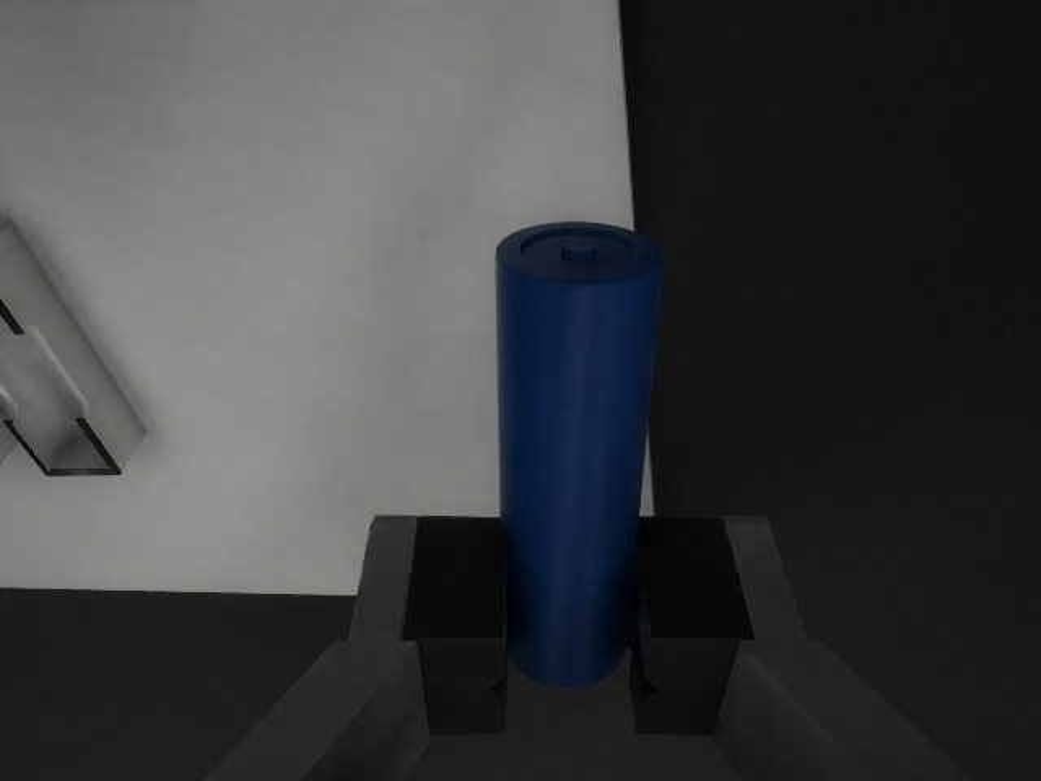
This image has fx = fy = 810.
the thin blue cylinder near column 583, row 311 length estimate	0.05 metres.
